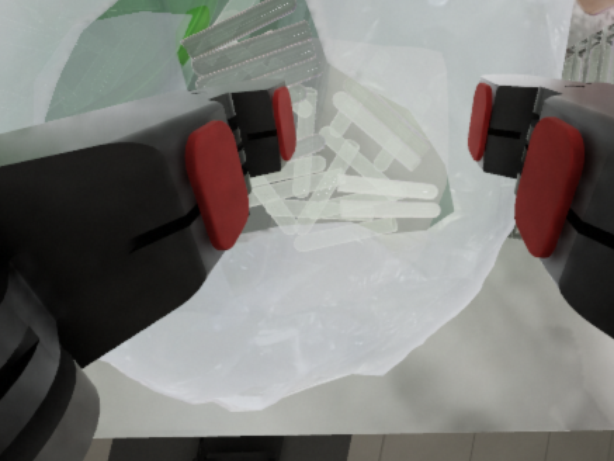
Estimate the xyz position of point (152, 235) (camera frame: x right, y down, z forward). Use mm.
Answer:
(-32, -1, 74)

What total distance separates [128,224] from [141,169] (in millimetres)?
11

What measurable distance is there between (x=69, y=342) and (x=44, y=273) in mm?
15

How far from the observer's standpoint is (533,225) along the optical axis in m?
0.07

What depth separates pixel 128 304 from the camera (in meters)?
0.07

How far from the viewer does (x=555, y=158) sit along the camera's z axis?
0.180ft

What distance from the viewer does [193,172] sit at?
2.87 inches

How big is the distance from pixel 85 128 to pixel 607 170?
0.11 m

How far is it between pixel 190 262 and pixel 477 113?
13.2cm

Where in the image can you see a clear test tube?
(388, 205)

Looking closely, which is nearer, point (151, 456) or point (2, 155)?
point (2, 155)

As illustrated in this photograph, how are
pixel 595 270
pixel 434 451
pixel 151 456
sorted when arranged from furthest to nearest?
1. pixel 434 451
2. pixel 151 456
3. pixel 595 270

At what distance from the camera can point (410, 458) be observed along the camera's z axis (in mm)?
1298

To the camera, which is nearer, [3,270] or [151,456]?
[3,270]

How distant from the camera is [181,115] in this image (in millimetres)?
77

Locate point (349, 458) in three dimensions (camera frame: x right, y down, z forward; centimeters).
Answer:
(20.7, 88.4, 127.0)

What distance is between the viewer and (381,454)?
1.28 metres

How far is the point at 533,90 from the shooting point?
3.47 inches
